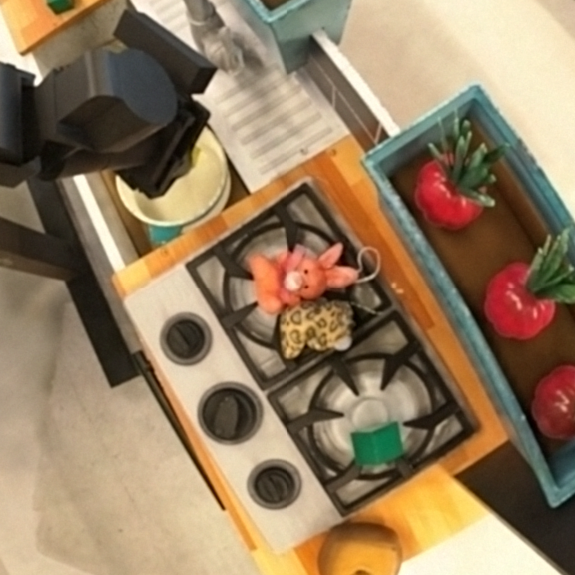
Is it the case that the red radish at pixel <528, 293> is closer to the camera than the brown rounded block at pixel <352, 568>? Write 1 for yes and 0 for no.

1

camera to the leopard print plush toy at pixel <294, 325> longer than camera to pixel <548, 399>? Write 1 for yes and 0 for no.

1

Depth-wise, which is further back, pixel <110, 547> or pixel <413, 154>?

I think pixel <110, 547>.

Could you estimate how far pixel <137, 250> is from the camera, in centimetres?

56.0 centimeters, roughly.

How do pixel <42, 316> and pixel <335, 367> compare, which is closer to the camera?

That's pixel <335, 367>.

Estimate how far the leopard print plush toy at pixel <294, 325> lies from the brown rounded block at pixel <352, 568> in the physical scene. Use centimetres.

The distance is about 22.4 centimeters.

